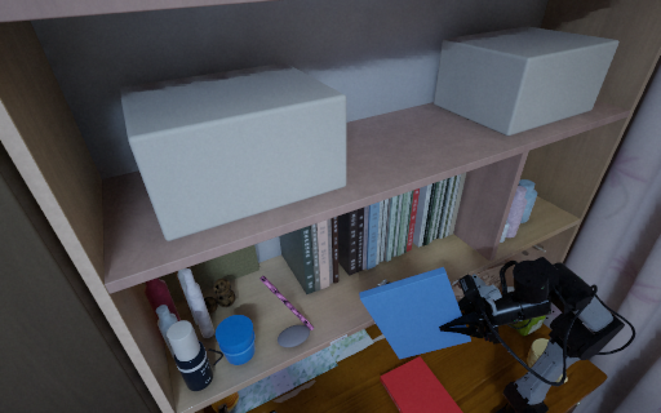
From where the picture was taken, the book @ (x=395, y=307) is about 68.4 cm away.
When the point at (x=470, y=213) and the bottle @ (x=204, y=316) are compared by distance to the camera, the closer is the bottle @ (x=204, y=316).
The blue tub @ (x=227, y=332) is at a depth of 69.9 cm.
